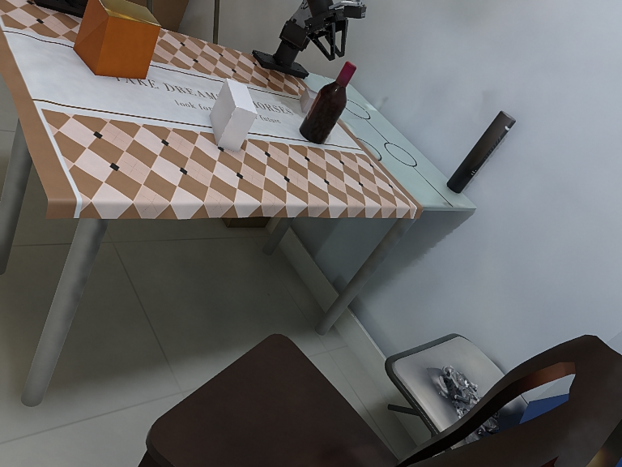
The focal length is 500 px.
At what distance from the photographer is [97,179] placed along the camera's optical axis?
734 millimetres

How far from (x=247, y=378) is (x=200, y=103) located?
0.602 m

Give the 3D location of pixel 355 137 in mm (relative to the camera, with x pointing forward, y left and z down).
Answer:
(1447, -129, -280)

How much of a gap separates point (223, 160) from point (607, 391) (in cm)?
73.5

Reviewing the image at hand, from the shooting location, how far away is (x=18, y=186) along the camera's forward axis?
3.999ft

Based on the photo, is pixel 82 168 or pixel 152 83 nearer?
pixel 82 168

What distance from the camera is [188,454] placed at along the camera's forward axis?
831 mm

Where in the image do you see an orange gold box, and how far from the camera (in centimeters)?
(131, 43), 97.2 centimeters

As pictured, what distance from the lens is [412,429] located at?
5.587 feet

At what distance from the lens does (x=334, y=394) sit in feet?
3.655

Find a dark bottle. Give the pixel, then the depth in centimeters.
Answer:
[326,100], 118.7 centimeters

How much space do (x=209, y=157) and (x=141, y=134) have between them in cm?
12.9

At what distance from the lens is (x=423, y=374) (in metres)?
1.265

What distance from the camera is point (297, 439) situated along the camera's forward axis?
38.25 inches

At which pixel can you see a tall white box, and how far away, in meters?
[233, 128], 0.976 meters

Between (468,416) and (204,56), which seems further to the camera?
(204,56)

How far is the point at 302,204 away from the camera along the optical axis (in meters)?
0.985

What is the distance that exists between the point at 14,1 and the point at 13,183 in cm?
41.7

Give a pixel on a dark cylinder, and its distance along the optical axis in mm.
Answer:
(500, 130), 1396 mm

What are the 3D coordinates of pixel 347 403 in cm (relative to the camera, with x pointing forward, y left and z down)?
(111.6, -8.3, 38.1)

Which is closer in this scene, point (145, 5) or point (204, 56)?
point (204, 56)
